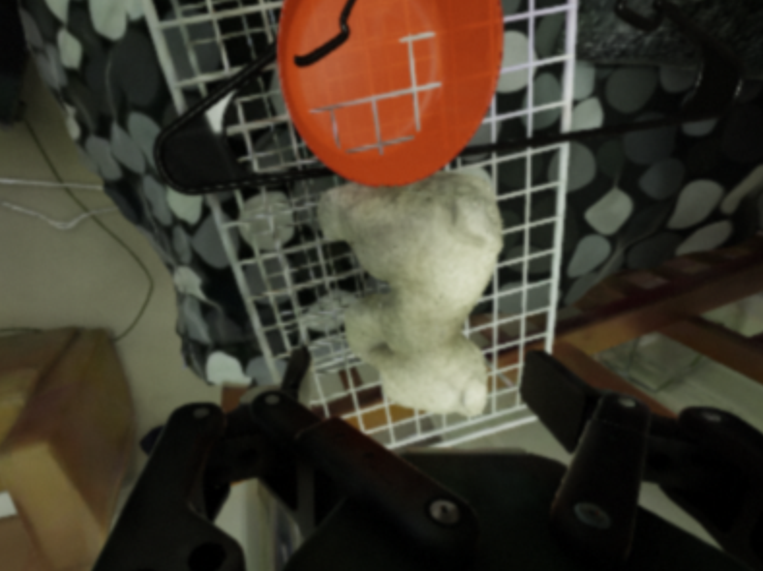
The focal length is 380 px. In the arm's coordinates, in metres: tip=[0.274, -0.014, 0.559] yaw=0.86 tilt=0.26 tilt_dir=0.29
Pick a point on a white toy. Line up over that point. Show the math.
White toy: pixel (419, 335)
Where the gripper would land: (291, 187)
Gap right in the picture ≈ 0.029 m
Gap up in the picture ≈ -0.023 m
Picture right, in the arm's axes = (cos(yaw), sin(yaw)) = (cos(0.86), sin(0.86)) = (0.652, 0.758)
Picture up, in the arm's axes = (-sin(yaw), cos(yaw)) = (-0.758, 0.652)
Move = gap right × picture right + gap up × picture up = 0.029 × (0.652, 0.758) + (-0.023) × (-0.758, 0.652) = (0.036, 0.007) m
New position = tip + move = (0.274, -0.014) + (0.036, 0.007) = (0.310, -0.007) m
Distance to move = √(0.036² + 0.007²) = 0.037 m
Lined up before the move (within 0.02 m)? 0.037 ≥ 0.02, so no
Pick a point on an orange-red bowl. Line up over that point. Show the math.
Orange-red bowl: pixel (465, 53)
Where the gripper would land: (291, 187)
Gap right in the picture ≈ 0.066 m
Gap up in the picture ≈ 0.128 m
Picture right, in the arm's axes = (cos(yaw), sin(yaw)) = (cos(0.86), sin(0.86)) = (0.652, 0.758)
Picture up, in the arm's axes = (-sin(yaw), cos(yaw)) = (-0.758, 0.652)
Move = gap right × picture right + gap up × picture up = 0.066 × (0.652, 0.758) + 0.128 × (-0.758, 0.652) = (-0.054, 0.133) m
New position = tip + move = (0.274, -0.014) + (-0.054, 0.133) = (0.220, 0.119) m
Distance to move = √((-0.054)² + 0.133²) = 0.144 m
Lined up before the move (within 0.02 m)? 0.144 ≥ 0.02, so no
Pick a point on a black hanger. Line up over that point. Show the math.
Black hanger: pixel (719, 93)
Where the gripper would land: (291, 187)
Gap right in the picture ≈ 0.284 m
Gap up in the picture ≈ 0.112 m
Picture right, in the arm's axes = (cos(yaw), sin(yaw)) = (cos(0.86), sin(0.86)) = (0.652, 0.758)
Picture up, in the arm's axes = (-sin(yaw), cos(yaw)) = (-0.758, 0.652)
Move = gap right × picture right + gap up × picture up = 0.284 × (0.652, 0.758) + 0.112 × (-0.758, 0.652) = (0.100, 0.288) m
New position = tip + move = (0.274, -0.014) + (0.100, 0.288) = (0.374, 0.274) m
Distance to move = √(0.100² + 0.288²) = 0.305 m
Lined up before the move (within 0.02 m)? 0.305 ≥ 0.02, so no
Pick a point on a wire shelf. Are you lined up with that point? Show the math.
Wire shelf: pixel (421, 436)
Where the gripper would land: (291, 187)
Gap right in the picture ≈ 0.080 m
Gap up in the picture ≈ -0.183 m
Picture right, in the arm's axes = (cos(yaw), sin(yaw)) = (cos(0.86), sin(0.86)) = (0.652, 0.758)
Picture up, in the arm's axes = (-sin(yaw), cos(yaw)) = (-0.758, 0.652)
Move = gap right × picture right + gap up × picture up = 0.080 × (0.652, 0.758) + (-0.183) × (-0.758, 0.652) = (0.191, -0.059) m
New position = tip + move = (0.274, -0.014) + (0.191, -0.059) = (0.465, -0.073) m
Distance to move = √(0.191² + (-0.059)²) = 0.200 m
Lined up (within 0.02 m)? 0.200 ≥ 0.02, so no
